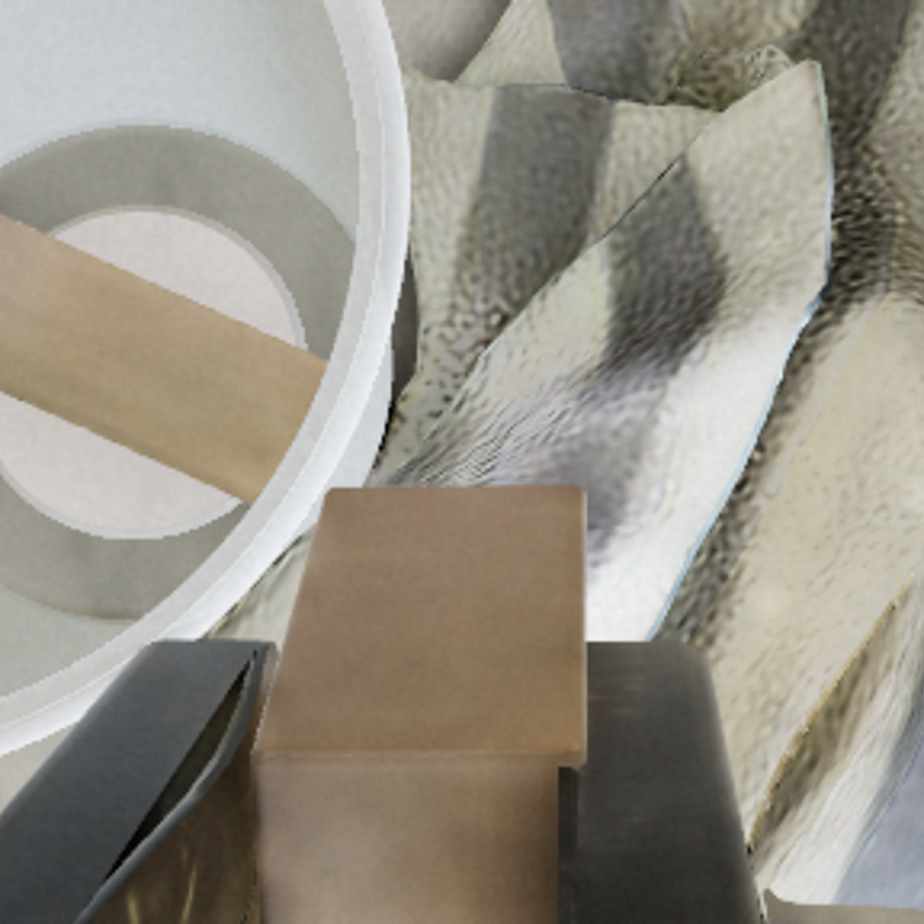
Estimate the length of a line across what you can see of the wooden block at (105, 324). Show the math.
True size ≈ 2.5 cm
Edge pixels: (63, 419), (129, 272)
Size in pixels = sqrt((129 - 63)^2 + (419 - 272)^2) = 161 px
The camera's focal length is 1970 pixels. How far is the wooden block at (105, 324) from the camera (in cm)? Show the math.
Depth = focal length * true size / size in pixels = 1970 * 2.5 / 161 = 30.6 cm
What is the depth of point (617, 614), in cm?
23.8
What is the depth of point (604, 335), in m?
0.270
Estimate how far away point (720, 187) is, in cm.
26.5
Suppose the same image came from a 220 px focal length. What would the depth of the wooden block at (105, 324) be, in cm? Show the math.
Depth = focal length * true size / size in pixels = 220 * 2.5 / 161 = 3.4 cm
